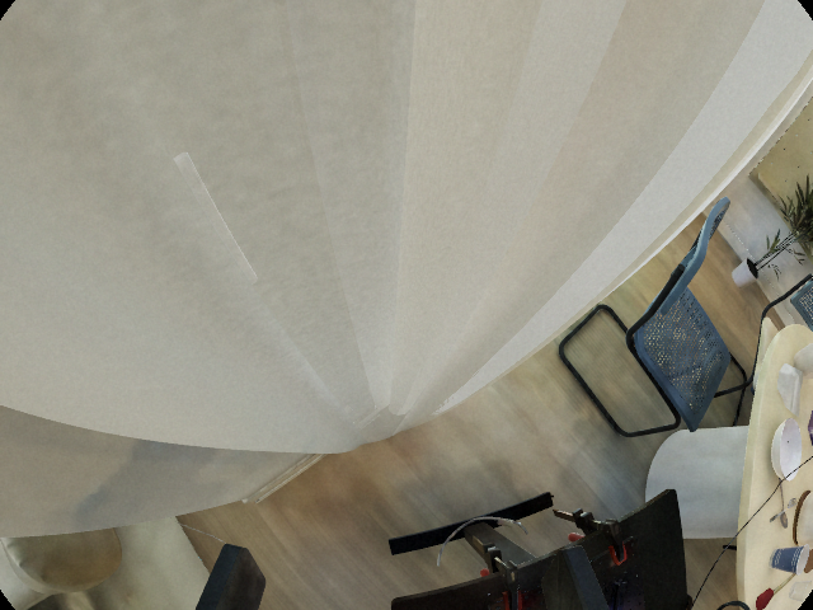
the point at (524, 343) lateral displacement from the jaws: Right: 0.072 m
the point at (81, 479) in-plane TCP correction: Left: 0.346 m; down: 0.147 m
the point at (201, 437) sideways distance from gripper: Left: 0.063 m
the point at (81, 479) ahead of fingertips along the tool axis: 0.088 m
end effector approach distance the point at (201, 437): 0.011 m
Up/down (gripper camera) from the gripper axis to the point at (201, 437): Up
